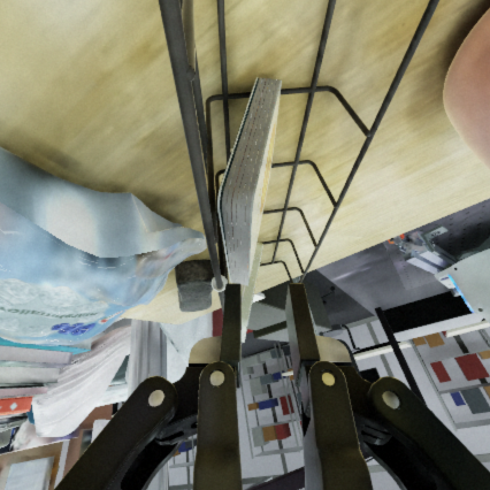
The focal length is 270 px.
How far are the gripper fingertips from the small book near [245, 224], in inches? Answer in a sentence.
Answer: Distance from the claw tips to the small book near [245, 224] is estimated at 1.6 inches.
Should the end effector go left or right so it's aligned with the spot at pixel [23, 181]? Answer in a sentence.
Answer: Relative to my fingers, the spot at pixel [23, 181] is on my left.
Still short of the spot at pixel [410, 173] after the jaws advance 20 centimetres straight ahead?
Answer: No.
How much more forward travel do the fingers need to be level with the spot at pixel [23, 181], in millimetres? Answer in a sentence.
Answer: Counting only the direction the gripper points, the spot at pixel [23, 181] is ahead of the jaw tips by 66 millimetres.
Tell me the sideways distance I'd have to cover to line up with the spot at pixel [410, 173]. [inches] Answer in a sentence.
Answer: The sideways correction needed to align the end effector with the spot at pixel [410, 173] is 6.5 inches right.
